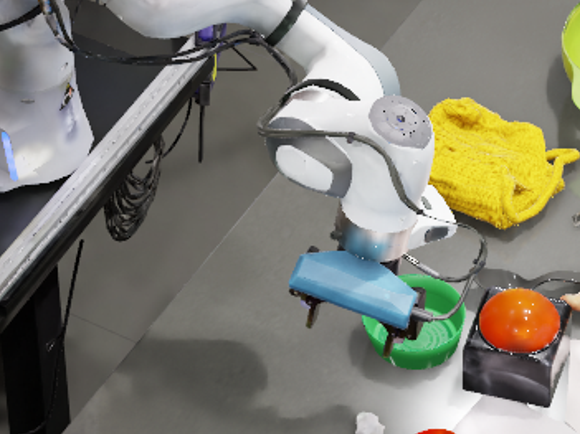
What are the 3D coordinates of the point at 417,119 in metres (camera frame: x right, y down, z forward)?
(0.134, -0.103, 4.116)

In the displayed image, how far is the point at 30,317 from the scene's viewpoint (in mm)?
4997

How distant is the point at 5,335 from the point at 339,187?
1019mm

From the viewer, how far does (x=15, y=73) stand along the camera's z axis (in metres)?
4.636

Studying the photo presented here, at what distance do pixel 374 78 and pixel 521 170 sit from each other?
48.1 centimetres

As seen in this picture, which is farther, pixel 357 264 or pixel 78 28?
pixel 78 28

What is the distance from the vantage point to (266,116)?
4194 millimetres

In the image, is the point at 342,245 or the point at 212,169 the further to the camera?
the point at 212,169

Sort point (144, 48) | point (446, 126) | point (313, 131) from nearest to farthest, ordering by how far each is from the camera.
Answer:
point (313, 131), point (446, 126), point (144, 48)

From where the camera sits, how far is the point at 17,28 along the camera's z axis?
4.591m

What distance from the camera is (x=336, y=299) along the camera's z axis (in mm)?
4173

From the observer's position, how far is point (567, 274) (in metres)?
4.527

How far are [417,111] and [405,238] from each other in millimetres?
152

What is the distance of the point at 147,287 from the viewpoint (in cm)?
580.1

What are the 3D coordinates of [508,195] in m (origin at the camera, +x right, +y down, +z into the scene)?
(0.256, -0.025, 4.578)

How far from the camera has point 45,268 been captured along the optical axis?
4.706m

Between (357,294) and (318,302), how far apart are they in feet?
0.509

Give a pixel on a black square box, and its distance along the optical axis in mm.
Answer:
(503, 350), 4370 mm
